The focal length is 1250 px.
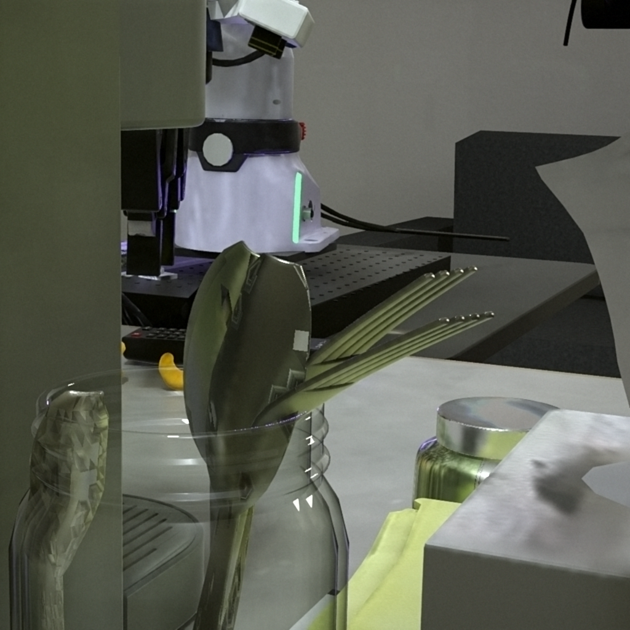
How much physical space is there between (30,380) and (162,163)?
1.481 feet

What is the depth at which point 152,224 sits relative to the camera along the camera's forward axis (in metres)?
0.80

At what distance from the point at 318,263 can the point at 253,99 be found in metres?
0.24

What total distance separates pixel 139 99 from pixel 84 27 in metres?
0.04

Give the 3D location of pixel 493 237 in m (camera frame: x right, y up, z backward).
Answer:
(0.243, 0.106, -1.700)

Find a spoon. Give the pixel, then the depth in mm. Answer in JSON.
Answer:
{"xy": [235, 262], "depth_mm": 288}

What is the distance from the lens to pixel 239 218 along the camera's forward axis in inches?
52.11

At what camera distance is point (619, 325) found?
8.35 inches

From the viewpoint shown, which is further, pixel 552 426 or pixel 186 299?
pixel 186 299

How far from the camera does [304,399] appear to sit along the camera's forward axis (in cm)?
28.0

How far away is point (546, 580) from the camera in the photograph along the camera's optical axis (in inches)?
8.69

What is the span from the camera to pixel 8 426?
37.1 centimetres

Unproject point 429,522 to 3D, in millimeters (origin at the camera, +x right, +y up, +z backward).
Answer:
(47, -85, -514)

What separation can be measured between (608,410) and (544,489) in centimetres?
59.8

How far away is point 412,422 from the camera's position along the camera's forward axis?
2.609 feet

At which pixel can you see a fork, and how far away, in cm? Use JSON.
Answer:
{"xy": [389, 350], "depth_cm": 26.2}

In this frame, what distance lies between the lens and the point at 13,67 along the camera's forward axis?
35.7 cm

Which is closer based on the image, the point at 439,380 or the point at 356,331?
the point at 356,331

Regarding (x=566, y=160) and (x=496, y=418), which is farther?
(x=496, y=418)
